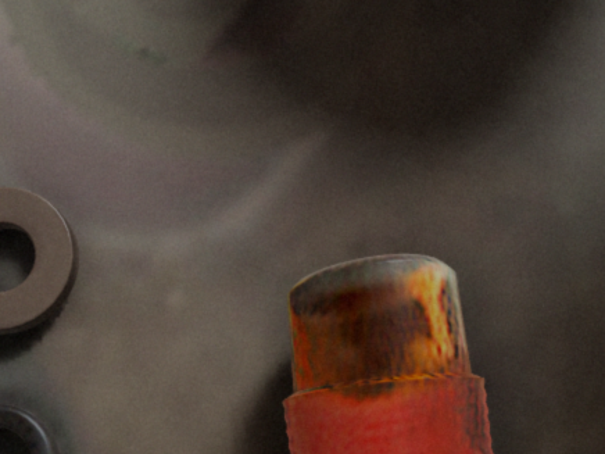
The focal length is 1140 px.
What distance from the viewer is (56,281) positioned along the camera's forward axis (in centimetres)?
19.0

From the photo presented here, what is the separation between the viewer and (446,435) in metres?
0.157

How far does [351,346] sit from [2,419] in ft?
0.201

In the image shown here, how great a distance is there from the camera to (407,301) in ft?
0.533

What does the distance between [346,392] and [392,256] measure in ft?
0.069

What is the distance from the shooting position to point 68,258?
191 millimetres

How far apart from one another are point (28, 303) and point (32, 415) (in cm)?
1.8

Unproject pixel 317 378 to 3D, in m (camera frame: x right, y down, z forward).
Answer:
(0.002, 0.022, 0.164)

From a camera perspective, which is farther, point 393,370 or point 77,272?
point 77,272

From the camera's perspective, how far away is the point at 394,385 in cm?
15.7

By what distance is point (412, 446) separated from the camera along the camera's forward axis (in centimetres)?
15.5

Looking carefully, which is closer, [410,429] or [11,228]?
[410,429]

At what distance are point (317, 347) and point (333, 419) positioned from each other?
0.011 metres

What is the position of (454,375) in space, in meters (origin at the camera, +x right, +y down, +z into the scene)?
(0.022, 0.021, 0.161)

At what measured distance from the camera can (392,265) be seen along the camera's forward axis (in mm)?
163

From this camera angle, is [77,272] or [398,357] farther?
[77,272]

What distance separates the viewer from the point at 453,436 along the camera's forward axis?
15.8 centimetres

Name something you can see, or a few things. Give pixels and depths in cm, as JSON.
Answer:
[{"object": "small black ring", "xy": [39, 433], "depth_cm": 18.4}]
